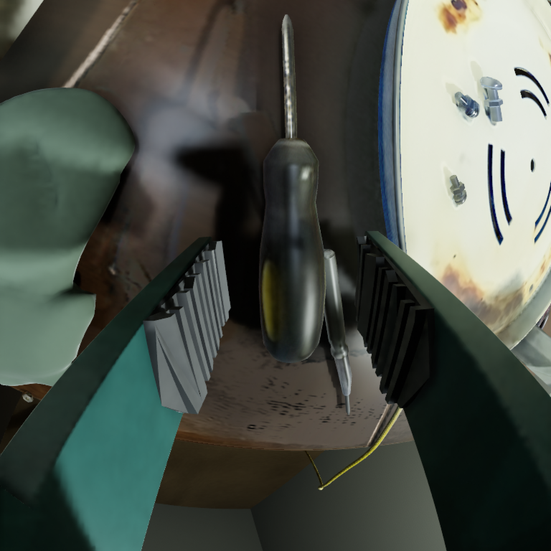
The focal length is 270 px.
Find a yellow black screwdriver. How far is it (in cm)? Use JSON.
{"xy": [281, 267], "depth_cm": 9.5}
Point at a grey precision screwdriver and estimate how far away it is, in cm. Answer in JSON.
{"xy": [336, 316], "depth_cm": 12.8}
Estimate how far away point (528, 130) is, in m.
0.101
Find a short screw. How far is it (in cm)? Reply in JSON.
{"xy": [473, 111], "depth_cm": 8.0}
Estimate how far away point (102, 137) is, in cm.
6.7
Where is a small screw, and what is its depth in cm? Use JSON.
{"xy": [490, 82], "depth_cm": 7.5}
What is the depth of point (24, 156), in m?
0.052
